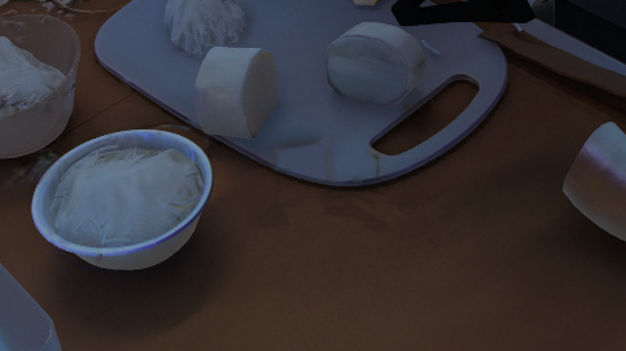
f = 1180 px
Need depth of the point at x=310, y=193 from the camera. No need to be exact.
About 79cm
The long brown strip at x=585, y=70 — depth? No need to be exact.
About 83cm
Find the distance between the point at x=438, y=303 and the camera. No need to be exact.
About 71cm
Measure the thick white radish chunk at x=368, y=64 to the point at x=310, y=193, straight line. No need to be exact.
About 10cm
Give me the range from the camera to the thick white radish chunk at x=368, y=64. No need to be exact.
About 82cm
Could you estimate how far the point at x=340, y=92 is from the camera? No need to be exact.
About 85cm
